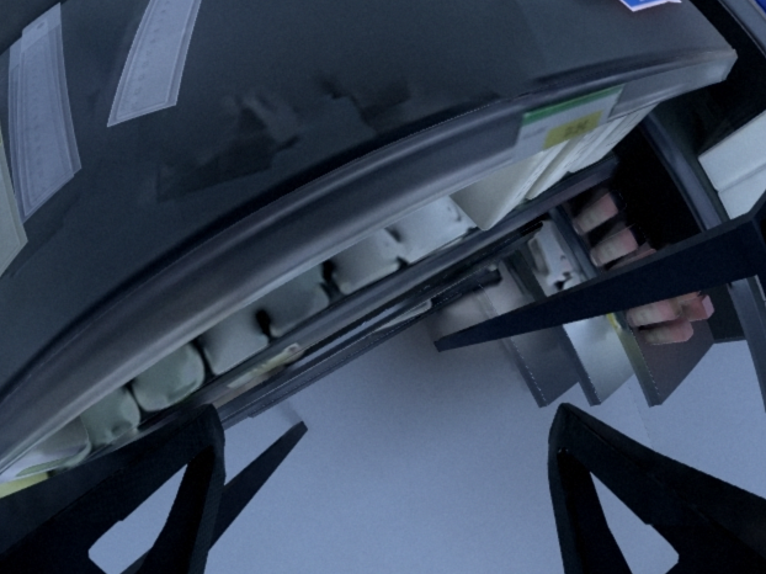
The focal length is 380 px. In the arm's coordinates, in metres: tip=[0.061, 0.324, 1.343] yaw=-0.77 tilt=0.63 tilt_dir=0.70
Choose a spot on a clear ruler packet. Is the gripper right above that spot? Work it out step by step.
Clear ruler packet: pixel (59, 161)
Where the gripper would land: (359, 373)
Offset right in the image ≈ -0.154 m
Offset up in the image ≈ 0.108 m
Image right, in the arm's axes = (cos(yaw), sin(yaw)) = (cos(-0.77), sin(-0.77)) = (0.718, -0.696)
Image up, in the arm's axes = (-sin(yaw), cos(yaw)) = (0.696, 0.718)
Move = offset right × image right + offset up × image up = -0.154 × (0.718, -0.696) + 0.108 × (0.696, 0.718) = (-0.035, 0.185) m
Target = tip + move = (0.061, 0.324) + (-0.035, 0.185) = (0.026, 0.509) m
Distance to move = √((-0.035)² + 0.185²) = 0.188 m
Lined up (within 0.02 m)? 0.188 ≥ 0.02, so no
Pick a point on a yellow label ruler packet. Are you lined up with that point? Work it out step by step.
Yellow label ruler packet: pixel (3, 239)
Where the gripper would land: (359, 373)
Offset right in the image ≈ -0.189 m
Offset up in the image ≈ 0.073 m
Image right, in the arm's axes = (cos(yaw), sin(yaw)) = (cos(-0.77), sin(-0.77)) = (0.718, -0.696)
Image up, in the arm's axes = (-sin(yaw), cos(yaw)) = (0.696, 0.718)
Move = offset right × image right + offset up × image up = -0.189 × (0.718, -0.696) + 0.073 × (0.696, 0.718) = (-0.085, 0.184) m
Target = tip + move = (0.061, 0.324) + (-0.085, 0.184) = (-0.024, 0.508) m
Distance to move = √((-0.085)² + 0.184²) = 0.203 m
Lined up (within 0.02 m)? 0.203 ≥ 0.02, so no
